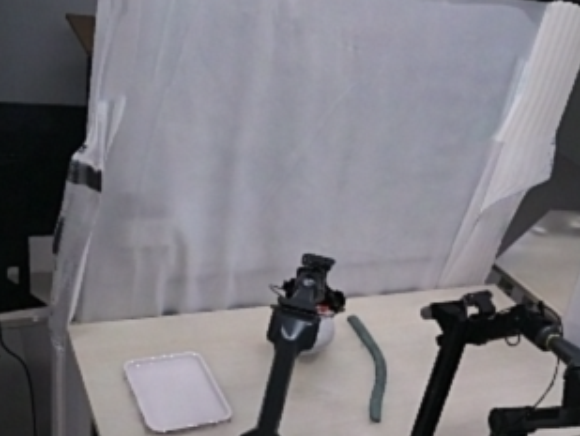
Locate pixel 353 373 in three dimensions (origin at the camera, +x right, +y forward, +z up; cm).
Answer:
(17.1, 192.9, -41.4)

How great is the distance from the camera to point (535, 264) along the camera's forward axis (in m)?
2.714

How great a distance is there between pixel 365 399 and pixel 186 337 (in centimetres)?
49.8

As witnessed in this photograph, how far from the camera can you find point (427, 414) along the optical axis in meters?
1.333

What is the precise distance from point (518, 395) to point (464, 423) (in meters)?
0.238

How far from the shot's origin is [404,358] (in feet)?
6.655

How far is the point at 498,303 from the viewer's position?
2.397 metres

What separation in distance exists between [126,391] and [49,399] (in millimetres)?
1139

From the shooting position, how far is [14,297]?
1.950 meters

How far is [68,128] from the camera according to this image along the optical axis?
6.032ft

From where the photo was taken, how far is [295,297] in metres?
1.518

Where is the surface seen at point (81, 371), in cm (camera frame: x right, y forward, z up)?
(-49.4, 176.6, -36.8)

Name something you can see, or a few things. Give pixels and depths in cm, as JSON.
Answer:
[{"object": "green scarf", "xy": [380, 367], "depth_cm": 193.2}, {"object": "white tray", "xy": [199, 403], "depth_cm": 172.1}]

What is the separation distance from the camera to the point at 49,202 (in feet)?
6.249
